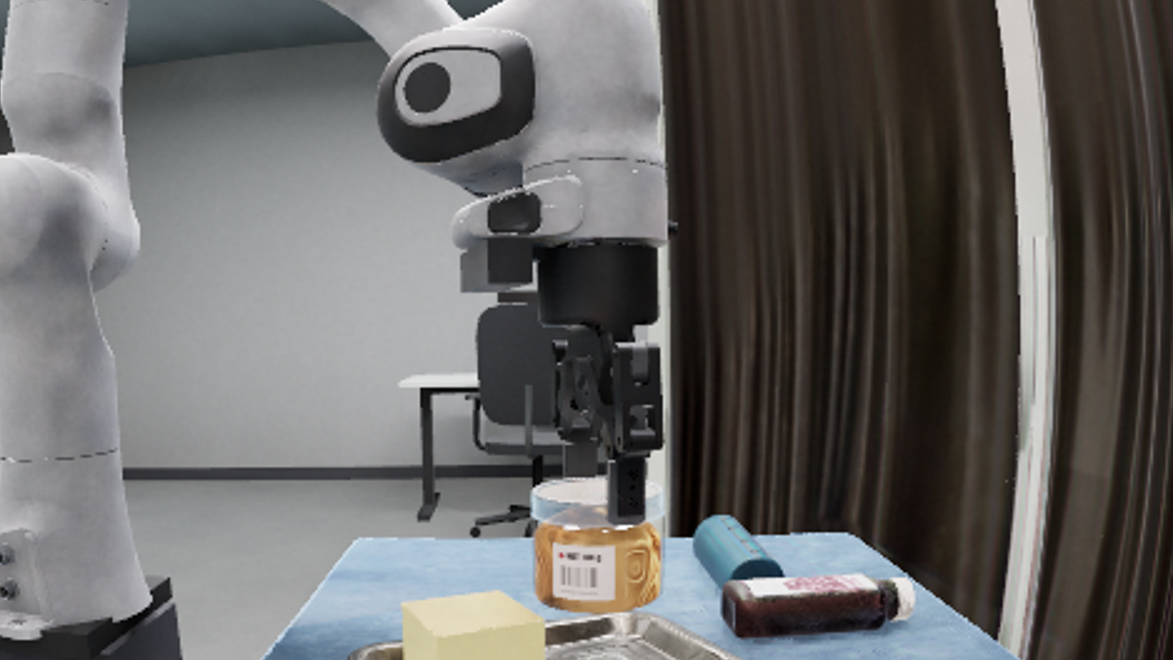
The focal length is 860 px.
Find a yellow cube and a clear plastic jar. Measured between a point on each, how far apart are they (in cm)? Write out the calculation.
Yellow cube: at (456, 636), depth ≈ 48.7 cm
Clear plastic jar: at (636, 568), depth ≈ 49.9 cm
Difference across the image ≈ 11.3 cm
Depth difference = 49.9 − 48.7 = 1.2 cm
Straight-line distance = √(difference across the image² + depth difference²) = √(11.3² + 1.2²) = 11.4 cm
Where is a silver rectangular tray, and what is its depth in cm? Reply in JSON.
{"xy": [629, 651], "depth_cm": 63.0}
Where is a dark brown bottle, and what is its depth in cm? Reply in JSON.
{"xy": [829, 613], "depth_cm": 63.2}
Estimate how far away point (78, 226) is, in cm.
60.2
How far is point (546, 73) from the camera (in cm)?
47.0
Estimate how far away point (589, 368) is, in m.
0.500
